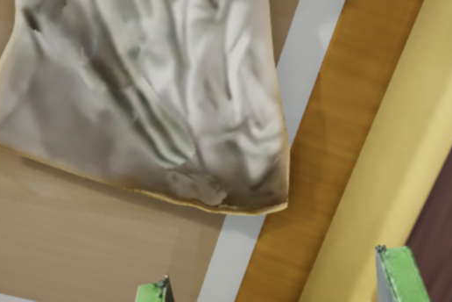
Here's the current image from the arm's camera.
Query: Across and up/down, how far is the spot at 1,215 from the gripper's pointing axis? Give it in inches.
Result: Left by 4.9 inches, down by 2.6 inches
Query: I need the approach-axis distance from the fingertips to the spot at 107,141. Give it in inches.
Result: 5.4 inches
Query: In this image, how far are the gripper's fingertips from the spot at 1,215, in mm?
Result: 209 millimeters
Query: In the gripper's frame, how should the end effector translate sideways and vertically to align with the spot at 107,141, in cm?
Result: Left by 6.6 centimeters, down by 2.0 centimeters
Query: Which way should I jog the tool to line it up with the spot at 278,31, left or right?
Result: Right
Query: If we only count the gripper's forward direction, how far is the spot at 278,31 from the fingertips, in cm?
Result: 15.3 centimeters
